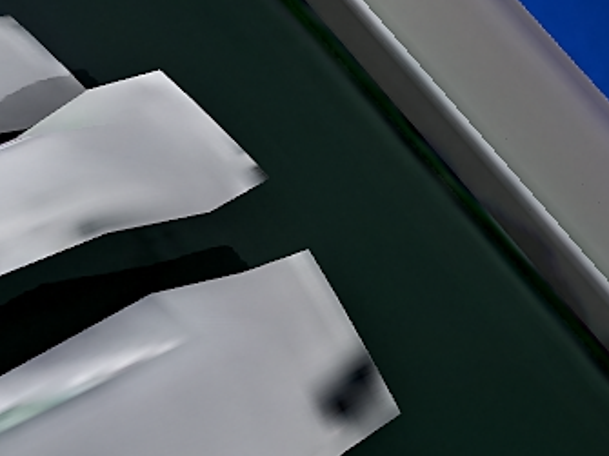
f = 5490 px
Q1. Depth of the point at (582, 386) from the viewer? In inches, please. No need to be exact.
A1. 24 inches

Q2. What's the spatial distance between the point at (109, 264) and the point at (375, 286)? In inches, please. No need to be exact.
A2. 1 inch

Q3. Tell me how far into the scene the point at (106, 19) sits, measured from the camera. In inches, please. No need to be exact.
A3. 25 inches

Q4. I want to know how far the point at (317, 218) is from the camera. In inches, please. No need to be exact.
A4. 24 inches

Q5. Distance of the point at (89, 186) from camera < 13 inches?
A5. no

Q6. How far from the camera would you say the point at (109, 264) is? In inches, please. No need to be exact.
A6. 24 inches

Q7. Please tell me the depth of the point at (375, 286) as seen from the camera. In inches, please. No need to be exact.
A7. 24 inches

